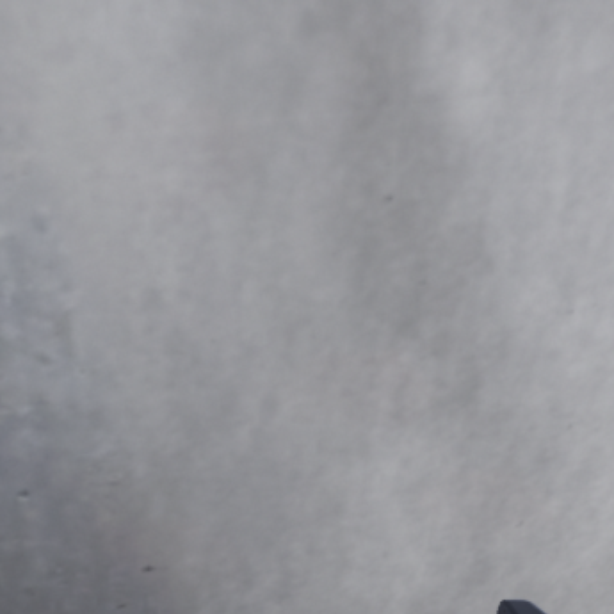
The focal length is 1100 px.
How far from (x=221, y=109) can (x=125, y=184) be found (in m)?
0.08

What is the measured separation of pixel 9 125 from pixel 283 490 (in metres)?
0.39

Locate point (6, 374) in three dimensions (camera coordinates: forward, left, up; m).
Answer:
(0.775, 0.217, -0.048)

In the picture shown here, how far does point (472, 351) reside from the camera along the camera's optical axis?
0.91m

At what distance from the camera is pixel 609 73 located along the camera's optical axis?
82.3cm

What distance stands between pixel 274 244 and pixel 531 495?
0.39 meters

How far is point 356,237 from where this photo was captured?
0.82 metres

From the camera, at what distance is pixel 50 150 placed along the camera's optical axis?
2.320 ft

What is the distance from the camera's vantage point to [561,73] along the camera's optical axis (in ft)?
2.66

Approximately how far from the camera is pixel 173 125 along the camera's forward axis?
0.73m

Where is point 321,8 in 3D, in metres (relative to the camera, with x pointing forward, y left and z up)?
(0.725, -0.008, 0.189)

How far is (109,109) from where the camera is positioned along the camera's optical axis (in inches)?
27.87

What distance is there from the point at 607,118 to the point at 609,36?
0.201ft

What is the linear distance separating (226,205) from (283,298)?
9.2 cm

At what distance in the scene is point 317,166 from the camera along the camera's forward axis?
2.557ft

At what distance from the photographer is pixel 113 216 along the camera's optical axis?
0.74 meters

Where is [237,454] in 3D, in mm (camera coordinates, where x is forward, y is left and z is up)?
(882, 56, -120)
